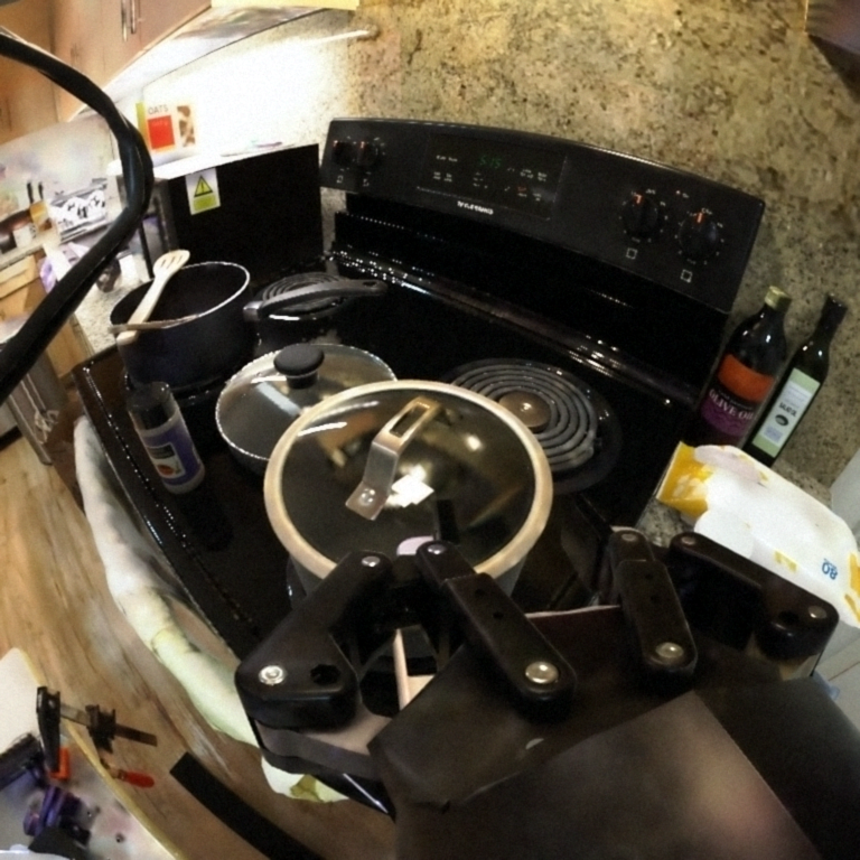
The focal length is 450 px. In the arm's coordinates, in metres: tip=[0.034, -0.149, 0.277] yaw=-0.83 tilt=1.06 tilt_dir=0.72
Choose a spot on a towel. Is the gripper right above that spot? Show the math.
Towel: at (150, 617)
Going straight down, the gripper lands at: (461, 665)
Error right in the picture ≈ -0.296 m
Error up in the picture ≈ 0.040 m
Picture right, in the arm's axes = (cos(yaw), sin(yaw)) = (cos(-0.83), sin(-0.83)) = (0.675, -0.738)
Picture up, in the arm's axes = (-sin(yaw), cos(yaw)) = (0.738, 0.675)
Move = error right * picture right + error up * picture up = -0.296 * (0.675, -0.738) + 0.040 * (0.738, 0.675) = (-0.170, 0.245) m
Target = tip + move = (0.034, -0.149) + (-0.170, 0.245) = (-0.136, 0.096) m
Length of the move = sqrt((-0.170)^2 + 0.245^2) = 0.298 m
Lined up (within 0.02 m)? 0.298 >= 0.02, so no
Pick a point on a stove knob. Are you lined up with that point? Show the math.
Stove knob: at (644, 208)
Going straight down, the gripper lands at: (461, 665)
Error right in the picture ≈ 0.228 m
Error up in the picture ≈ 0.385 m
Picture right, in the arm's axes = (cos(yaw), sin(yaw)) = (cos(-0.83), sin(-0.83)) = (0.675, -0.738)
Picture up, in the arm's axes = (-sin(yaw), cos(yaw)) = (0.738, 0.675)
Move = error right * picture right + error up * picture up = 0.228 * (0.675, -0.738) + 0.385 * (0.738, 0.675) = (0.438, 0.092) m
Target = tip + move = (0.034, -0.149) + (0.438, 0.092) = (0.472, -0.057) m
Length of the move = sqrt(0.438^2 + 0.092^2) = 0.448 m
Lined up (within 0.02 m)? 0.448 >= 0.02, so no
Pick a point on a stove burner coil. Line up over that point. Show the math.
Stove burner coil: at (534, 390)
Going straight down, the gripper lands at: (461, 665)
Error right in the picture ≈ 0.110 m
Error up in the picture ≈ 0.316 m
Picture right, in the arm's axes = (cos(yaw), sin(yaw)) = (cos(-0.83), sin(-0.83)) = (0.675, -0.738)
Picture up, in the arm's axes = (-sin(yaw), cos(yaw)) = (0.738, 0.675)
Move = error right * picture right + error up * picture up = 0.110 * (0.675, -0.738) + 0.316 * (0.738, 0.675) = (0.307, 0.132) m
Target = tip + move = (0.034, -0.149) + (0.307, 0.132) = (0.341, -0.017) m
Length of the move = sqrt(0.307^2 + 0.132^2) = 0.334 m
Lined up to begin with (within 0.02 m)? 0.334 >= 0.02, so no
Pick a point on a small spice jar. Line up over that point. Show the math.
Small spice jar: at (178, 443)
Going straight down, the gripper lands at: (461, 665)
Error right in the picture ≈ -0.256 m
Error up in the picture ≈ 0.169 m
Picture right, in the arm's axes = (cos(yaw), sin(yaw)) = (cos(-0.83), sin(-0.83)) = (0.675, -0.738)
Picture up, in the arm's axes = (-sin(yaw), cos(yaw)) = (0.738, 0.675)
Move = error right * picture right + error up * picture up = -0.256 * (0.675, -0.738) + 0.169 * (0.738, 0.675) = (-0.048, 0.303) m
Target = tip + move = (0.034, -0.149) + (-0.048, 0.303) = (-0.014, 0.154) m
Length of the move = sqrt((-0.048)^2 + 0.303^2) = 0.307 m
Lined up to begin with (within 0.02 m)? 0.307 >= 0.02, so no
